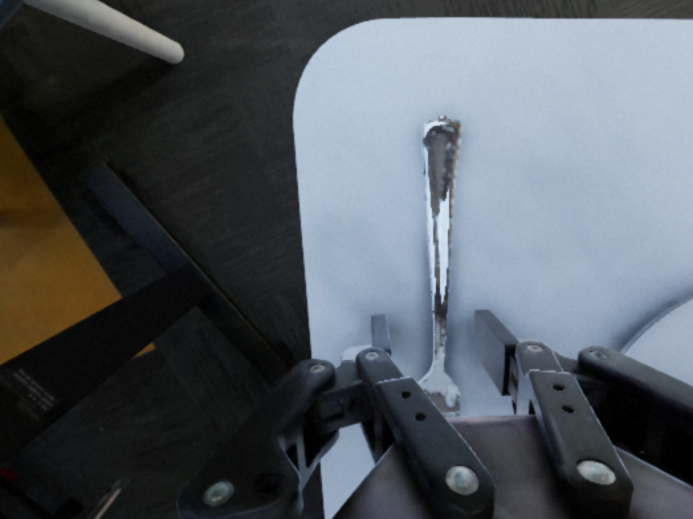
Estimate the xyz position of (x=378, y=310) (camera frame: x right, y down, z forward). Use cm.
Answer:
(1.6, 2.5, 17.2)

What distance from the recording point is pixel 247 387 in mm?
910

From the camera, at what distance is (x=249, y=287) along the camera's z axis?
84.1cm

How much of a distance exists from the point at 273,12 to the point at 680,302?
79.2 cm

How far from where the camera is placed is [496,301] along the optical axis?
167 millimetres

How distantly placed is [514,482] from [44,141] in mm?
1016

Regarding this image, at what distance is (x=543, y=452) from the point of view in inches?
3.01

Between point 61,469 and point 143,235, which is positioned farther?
point 61,469

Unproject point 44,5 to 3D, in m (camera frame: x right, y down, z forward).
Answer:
(-0.402, -0.340, 0.499)

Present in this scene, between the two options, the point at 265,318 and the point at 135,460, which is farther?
the point at 135,460

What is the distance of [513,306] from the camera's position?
0.167 meters

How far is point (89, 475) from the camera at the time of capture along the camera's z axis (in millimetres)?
1003

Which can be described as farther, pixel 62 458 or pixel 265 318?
pixel 62 458

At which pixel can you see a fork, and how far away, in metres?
(441,155), 0.148 metres

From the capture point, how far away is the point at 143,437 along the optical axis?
37.91 inches

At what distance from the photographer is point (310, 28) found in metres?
0.696

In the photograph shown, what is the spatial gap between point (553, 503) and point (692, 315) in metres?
0.133

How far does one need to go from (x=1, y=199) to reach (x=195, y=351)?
1.729 feet
